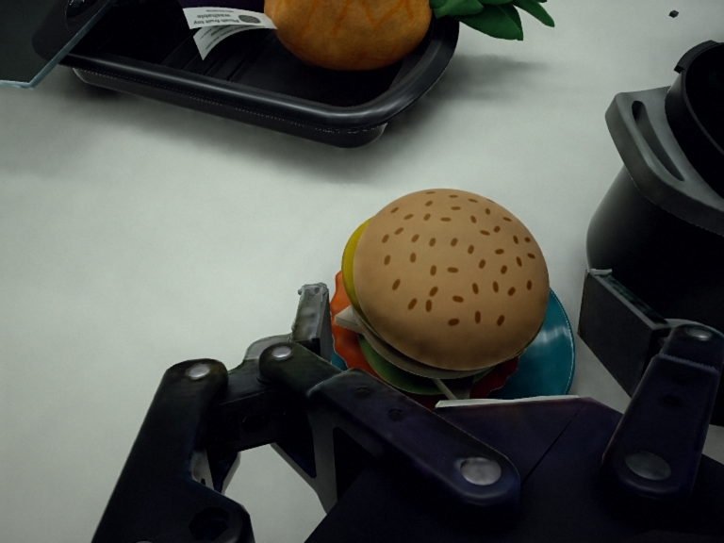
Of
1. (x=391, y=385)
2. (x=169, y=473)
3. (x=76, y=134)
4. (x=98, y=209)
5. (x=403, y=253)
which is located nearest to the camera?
(x=169, y=473)

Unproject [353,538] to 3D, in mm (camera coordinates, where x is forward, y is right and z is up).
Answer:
(73, -1, -40)

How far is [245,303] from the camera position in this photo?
223 mm

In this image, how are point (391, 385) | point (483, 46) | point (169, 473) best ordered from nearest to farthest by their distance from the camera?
point (169, 473), point (391, 385), point (483, 46)

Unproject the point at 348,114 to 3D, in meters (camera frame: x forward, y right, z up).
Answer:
(0.245, -0.007, 0.078)

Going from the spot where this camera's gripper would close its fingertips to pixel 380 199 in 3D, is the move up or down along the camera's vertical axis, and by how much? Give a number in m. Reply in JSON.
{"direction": "up", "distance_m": 0.044}

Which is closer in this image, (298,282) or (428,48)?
(298,282)

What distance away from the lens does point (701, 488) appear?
78mm

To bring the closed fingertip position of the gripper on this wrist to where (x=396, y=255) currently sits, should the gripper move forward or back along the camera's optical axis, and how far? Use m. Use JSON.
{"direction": "back", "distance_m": 0.022}

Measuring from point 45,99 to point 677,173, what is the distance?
343 mm

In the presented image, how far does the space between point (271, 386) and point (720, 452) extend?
173 mm

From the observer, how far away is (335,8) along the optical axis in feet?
0.82

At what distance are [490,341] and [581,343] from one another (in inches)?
3.24

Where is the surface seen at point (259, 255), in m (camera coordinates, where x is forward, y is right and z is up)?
(0.237, -0.049, 0.007)

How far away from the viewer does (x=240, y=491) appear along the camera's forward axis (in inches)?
7.06

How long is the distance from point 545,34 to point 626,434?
1.051 feet

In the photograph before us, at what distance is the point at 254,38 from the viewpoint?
334 mm

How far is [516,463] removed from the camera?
8.4 cm

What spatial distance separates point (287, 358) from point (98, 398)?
12.9 centimetres

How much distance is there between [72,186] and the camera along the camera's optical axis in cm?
26.6

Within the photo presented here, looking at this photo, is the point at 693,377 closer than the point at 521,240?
Yes

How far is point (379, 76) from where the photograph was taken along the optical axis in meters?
0.31

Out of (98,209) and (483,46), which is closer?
(98,209)

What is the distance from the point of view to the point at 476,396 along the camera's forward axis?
17.9 cm

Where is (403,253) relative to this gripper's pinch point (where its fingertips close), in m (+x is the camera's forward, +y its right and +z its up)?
(-0.023, -0.018, 0.013)

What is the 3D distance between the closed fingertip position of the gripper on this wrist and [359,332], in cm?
3.6

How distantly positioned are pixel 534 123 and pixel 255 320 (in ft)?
0.63
